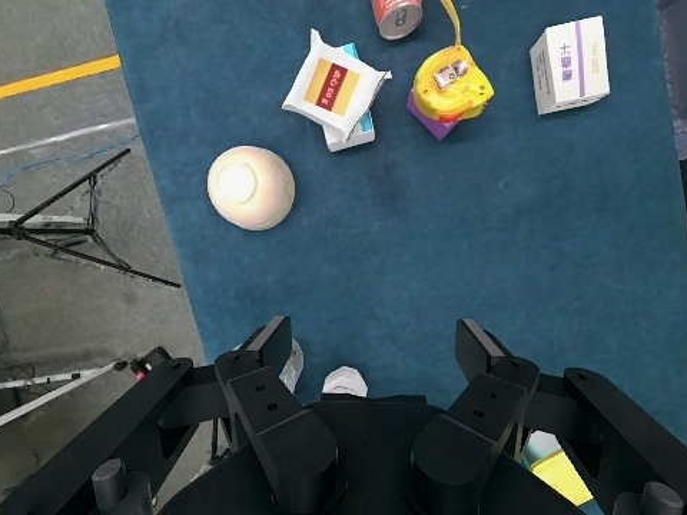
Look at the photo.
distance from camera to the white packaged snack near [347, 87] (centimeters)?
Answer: It's 31.5 centimeters away.
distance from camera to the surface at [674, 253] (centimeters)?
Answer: It's 34.3 centimeters away.
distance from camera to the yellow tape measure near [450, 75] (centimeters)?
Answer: It's 28.2 centimeters away.
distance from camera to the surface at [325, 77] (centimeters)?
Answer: It's 31.8 centimeters away.
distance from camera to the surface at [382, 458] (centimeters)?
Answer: It's 6.0 centimeters away.
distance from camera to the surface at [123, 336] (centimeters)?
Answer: It's 128.7 centimeters away.
